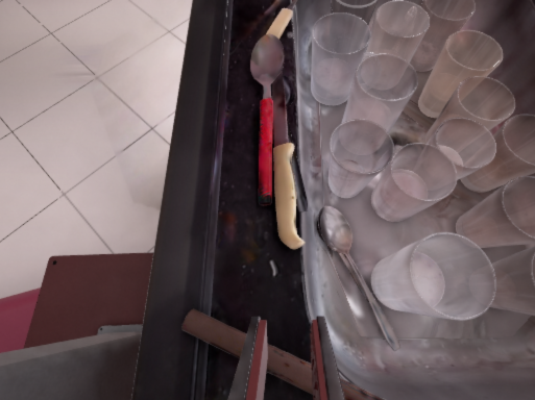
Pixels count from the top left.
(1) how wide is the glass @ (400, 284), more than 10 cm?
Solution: no
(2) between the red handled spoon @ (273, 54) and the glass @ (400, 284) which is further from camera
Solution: the red handled spoon
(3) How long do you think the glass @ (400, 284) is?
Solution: 11.7 cm
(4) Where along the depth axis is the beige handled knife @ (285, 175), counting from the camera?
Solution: 22.5 cm
